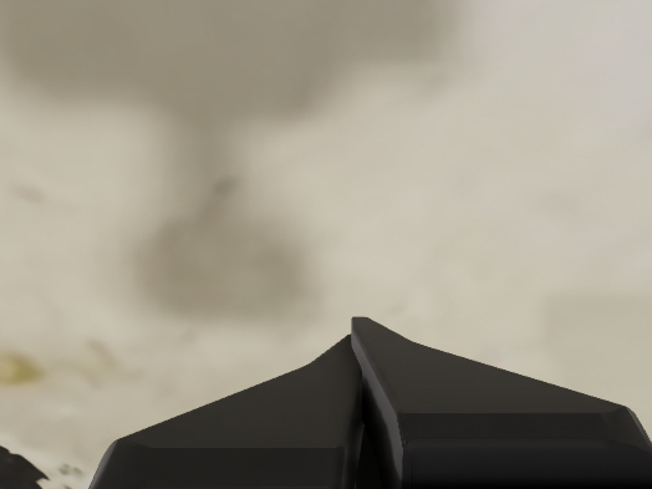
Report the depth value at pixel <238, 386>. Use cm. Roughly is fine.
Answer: 25
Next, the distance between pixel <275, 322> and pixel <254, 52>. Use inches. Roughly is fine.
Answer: 3
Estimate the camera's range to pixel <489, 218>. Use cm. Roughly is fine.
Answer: 22
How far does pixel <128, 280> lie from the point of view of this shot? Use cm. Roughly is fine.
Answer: 23
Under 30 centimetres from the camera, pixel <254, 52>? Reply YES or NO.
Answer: YES
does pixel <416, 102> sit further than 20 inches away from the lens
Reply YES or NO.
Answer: NO
